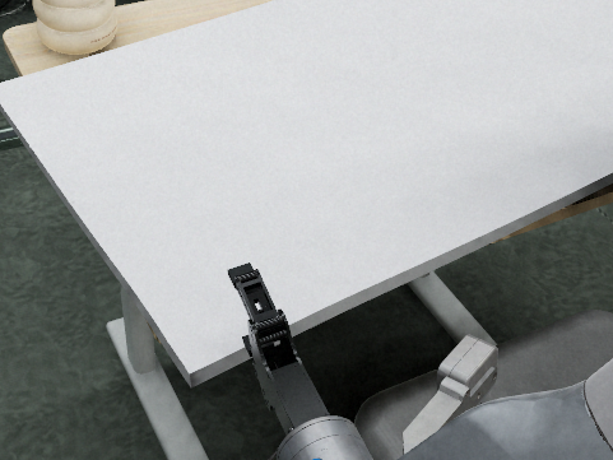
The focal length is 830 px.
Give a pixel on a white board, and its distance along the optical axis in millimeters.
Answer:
(492,84), 1007 millimeters

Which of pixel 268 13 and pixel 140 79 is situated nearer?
pixel 140 79

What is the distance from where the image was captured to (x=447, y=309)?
1596mm

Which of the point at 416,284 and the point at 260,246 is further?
the point at 416,284

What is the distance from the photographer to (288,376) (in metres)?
0.561

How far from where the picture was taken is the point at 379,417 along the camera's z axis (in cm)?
109.5

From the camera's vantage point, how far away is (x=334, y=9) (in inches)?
44.24

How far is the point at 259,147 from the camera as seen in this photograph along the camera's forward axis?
90.2cm

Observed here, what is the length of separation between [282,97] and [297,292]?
1.014 feet

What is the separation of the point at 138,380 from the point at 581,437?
113.6cm

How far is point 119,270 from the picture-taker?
2.475 ft

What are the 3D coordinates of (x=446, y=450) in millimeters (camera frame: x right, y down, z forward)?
(68, 108, 405)

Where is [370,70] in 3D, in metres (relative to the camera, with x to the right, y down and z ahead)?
(0.075, -0.190, 1.019)

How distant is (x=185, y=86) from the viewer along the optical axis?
0.982m

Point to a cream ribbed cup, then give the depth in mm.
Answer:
[80,29], 1043 mm

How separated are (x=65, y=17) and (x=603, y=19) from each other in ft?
2.252

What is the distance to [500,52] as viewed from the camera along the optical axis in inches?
41.69

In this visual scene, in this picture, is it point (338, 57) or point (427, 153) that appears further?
point (338, 57)

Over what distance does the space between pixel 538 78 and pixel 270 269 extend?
45.3 cm
